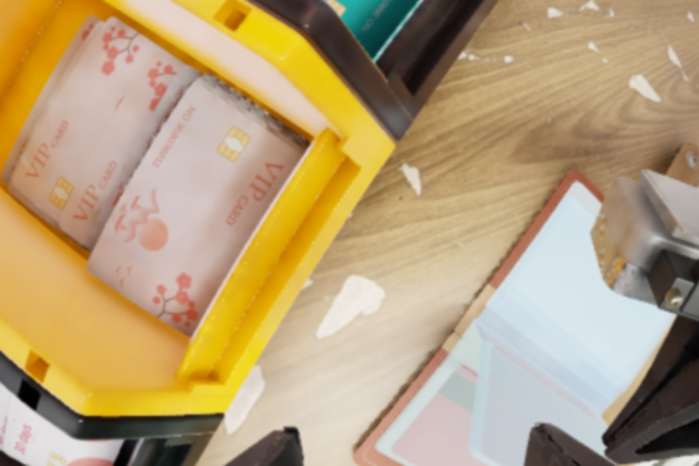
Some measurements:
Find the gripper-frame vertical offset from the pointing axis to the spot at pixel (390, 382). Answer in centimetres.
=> Move the gripper 5.1 centimeters down.
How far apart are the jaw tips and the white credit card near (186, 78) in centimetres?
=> It measures 15.7 centimeters.
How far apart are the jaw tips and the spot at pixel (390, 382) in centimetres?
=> It measures 10.9 centimeters.
